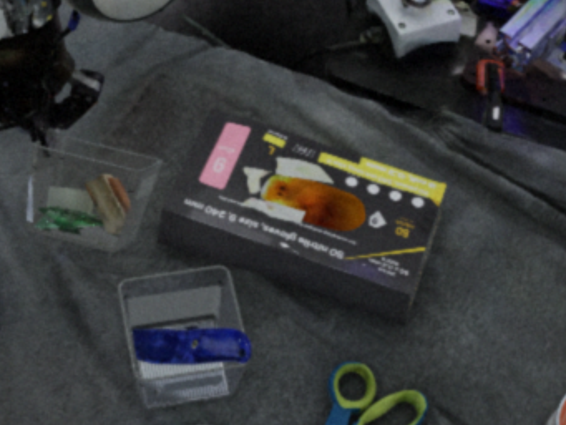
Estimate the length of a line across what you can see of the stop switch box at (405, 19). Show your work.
Physical span ≈ 10.5 cm
Edges: (358, 41), (449, 0)
Span in pixels = sqrt((449 - 358)^2 + (41 - 0)^2) = 100 px
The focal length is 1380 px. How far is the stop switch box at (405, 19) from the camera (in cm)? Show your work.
Depth = focal length * physical span / span in pixels = 1380 * 10.5 / 100 = 144.9 cm
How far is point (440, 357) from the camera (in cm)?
125.4
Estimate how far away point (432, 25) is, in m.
1.44
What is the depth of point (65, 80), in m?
1.13
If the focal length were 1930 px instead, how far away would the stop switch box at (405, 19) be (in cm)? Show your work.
Depth = focal length * physical span / span in pixels = 1930 * 10.5 / 100 = 202.7 cm
